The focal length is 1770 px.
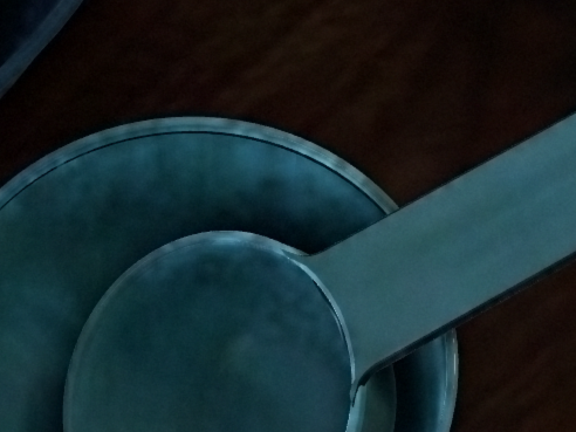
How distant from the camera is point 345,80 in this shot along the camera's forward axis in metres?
0.388

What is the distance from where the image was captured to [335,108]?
385 millimetres

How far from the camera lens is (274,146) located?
32.0 centimetres

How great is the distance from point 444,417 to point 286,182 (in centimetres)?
6.0

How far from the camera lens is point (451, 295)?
0.298 meters

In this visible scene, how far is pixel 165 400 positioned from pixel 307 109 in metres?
0.076

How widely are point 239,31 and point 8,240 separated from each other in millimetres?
93

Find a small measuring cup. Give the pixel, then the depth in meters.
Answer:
(183, 410), 0.346 meters

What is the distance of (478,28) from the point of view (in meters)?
0.395

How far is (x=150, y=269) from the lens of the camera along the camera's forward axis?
0.328 metres

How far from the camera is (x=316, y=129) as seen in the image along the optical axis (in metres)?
0.382

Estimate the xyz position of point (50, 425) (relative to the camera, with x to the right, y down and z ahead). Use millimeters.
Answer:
(-45, 40, 343)

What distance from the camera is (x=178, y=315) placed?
0.343 m

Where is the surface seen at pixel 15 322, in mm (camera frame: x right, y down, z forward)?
(-50, 20, 336)
